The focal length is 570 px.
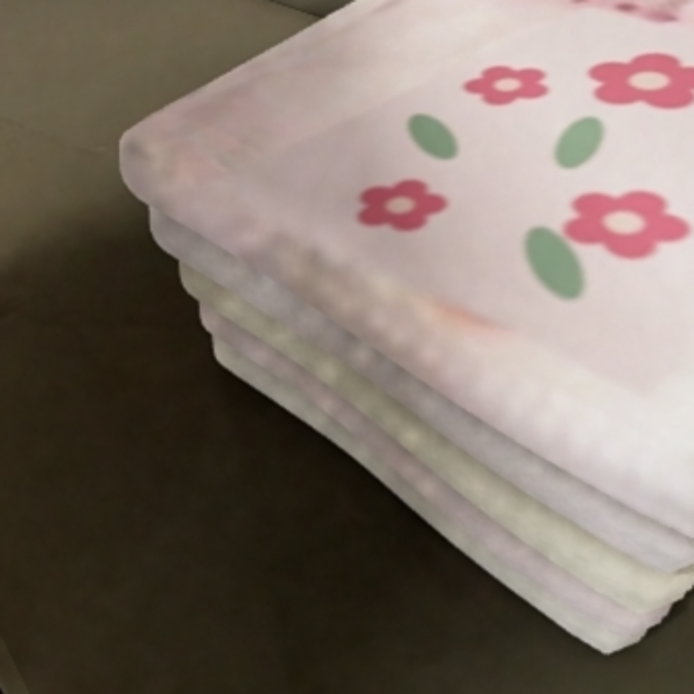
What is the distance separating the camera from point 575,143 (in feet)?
0.650

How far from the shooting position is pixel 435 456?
0.618ft

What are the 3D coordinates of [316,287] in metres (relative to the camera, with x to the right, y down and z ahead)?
(-0.008, -0.016, 0.182)

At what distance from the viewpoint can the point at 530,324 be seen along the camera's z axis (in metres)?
0.145

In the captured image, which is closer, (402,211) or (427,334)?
(427,334)

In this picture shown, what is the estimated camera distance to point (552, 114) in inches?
8.37

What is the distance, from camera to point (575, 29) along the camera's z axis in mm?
256

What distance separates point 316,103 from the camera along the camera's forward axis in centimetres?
24.4

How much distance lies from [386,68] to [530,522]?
0.191 metres

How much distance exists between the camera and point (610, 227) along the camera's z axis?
0.544 ft

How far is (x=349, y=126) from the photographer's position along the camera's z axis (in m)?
0.228

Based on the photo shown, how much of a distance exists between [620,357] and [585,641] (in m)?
0.124

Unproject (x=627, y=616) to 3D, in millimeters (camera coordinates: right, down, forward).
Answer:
(89, 85, 162)

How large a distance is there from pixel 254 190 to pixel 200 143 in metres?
0.043

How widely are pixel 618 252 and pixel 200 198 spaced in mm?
138

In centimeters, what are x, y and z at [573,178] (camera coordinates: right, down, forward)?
(7.2, -5.1, 18.5)

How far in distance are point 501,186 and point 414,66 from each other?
92mm

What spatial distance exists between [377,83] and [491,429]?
6.16 inches

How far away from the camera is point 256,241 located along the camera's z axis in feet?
0.650

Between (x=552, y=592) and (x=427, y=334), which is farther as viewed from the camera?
(x=552, y=592)
